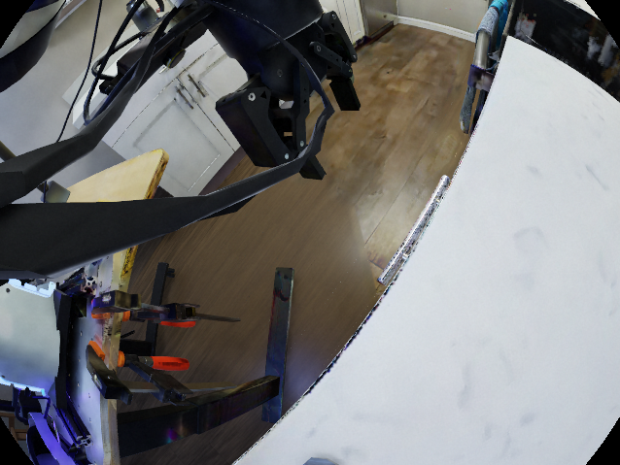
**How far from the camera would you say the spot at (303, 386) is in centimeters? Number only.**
89.6

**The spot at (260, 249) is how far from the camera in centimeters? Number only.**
119.1

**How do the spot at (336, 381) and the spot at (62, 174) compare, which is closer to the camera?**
spot at (336, 381)

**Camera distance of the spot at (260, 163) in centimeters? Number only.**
16.5

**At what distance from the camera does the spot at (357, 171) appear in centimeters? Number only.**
121.5

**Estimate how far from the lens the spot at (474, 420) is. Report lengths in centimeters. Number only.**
7.2

